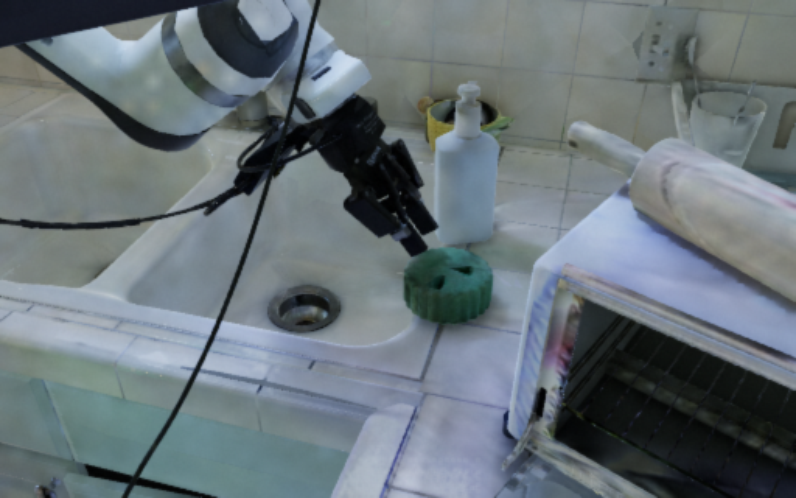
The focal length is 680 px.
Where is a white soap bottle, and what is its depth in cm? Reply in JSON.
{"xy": [478, 161], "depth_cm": 81.5}
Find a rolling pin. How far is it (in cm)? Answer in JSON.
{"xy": [697, 206], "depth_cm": 48.1}
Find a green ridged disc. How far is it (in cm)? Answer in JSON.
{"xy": [465, 280], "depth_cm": 73.8}
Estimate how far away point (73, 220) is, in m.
1.279
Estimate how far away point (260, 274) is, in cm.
115.2
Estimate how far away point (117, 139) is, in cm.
118.7
